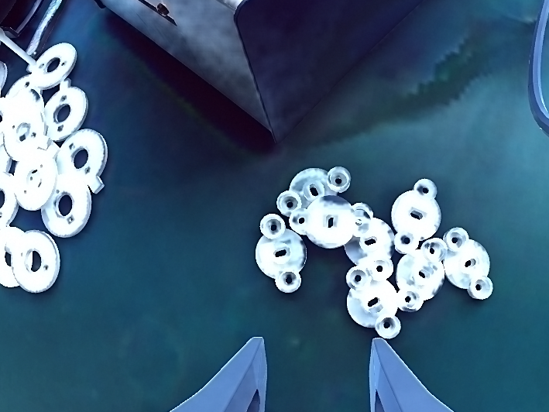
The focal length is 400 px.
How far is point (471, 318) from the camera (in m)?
0.142
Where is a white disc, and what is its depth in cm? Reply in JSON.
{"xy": [296, 260], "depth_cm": 14.3}
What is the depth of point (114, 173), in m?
0.150
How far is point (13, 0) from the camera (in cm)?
14.9
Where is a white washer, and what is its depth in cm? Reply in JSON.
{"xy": [5, 273], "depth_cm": 14.1}
